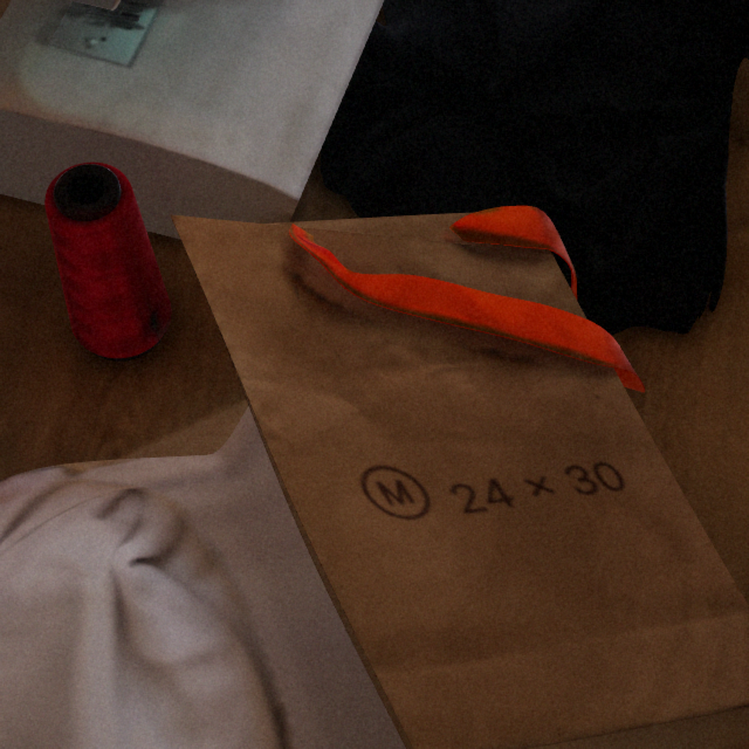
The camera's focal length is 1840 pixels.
Q: I'm curious how wide the red thread cone is. Answer in centimeters.
A: Best guess: 4.7 cm.
Q: Say which is nearer to the lens: the red thread cone or the brown paper bag.
A: The brown paper bag is closer.
